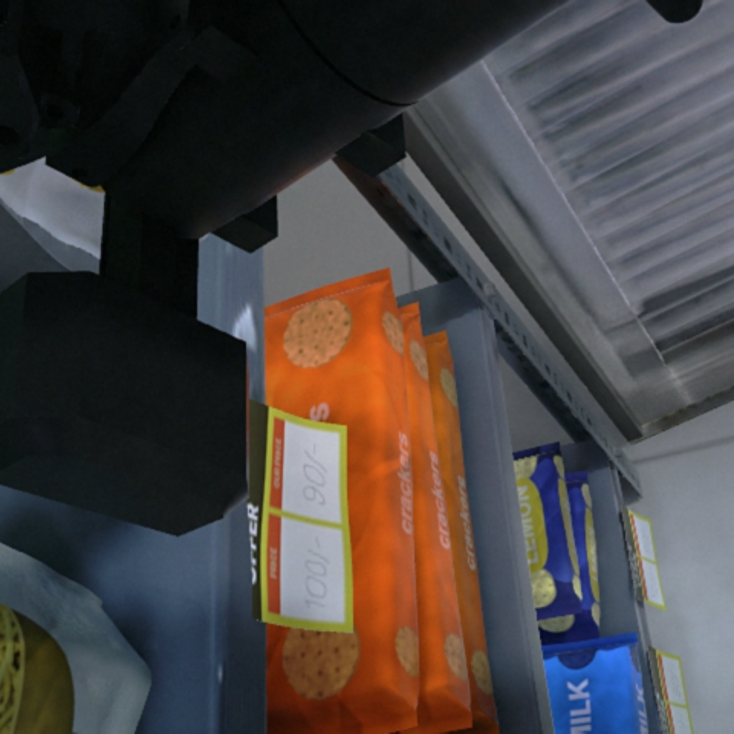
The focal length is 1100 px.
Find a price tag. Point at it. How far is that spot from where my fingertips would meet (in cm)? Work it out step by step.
Where the fingertips would meet: at (357, 501), depth ~ 11.2 cm
Price tag: at (317, 513), depth ~ 50.4 cm
Forward = object depth - fingertip depth = 50.4 - 11.2 = 39.2 cm
Right of the fingertips ~ 0.9 cm
Down from the fingertips ~ 5.3 cm
Distance = sqrt(forward**2 + right**2 + down**2) = sqrt(39.2**2 + 0.9**2 + 5.3**2) = 39.6 cm
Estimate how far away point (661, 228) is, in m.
1.029
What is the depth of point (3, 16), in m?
0.201
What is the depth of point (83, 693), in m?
0.417
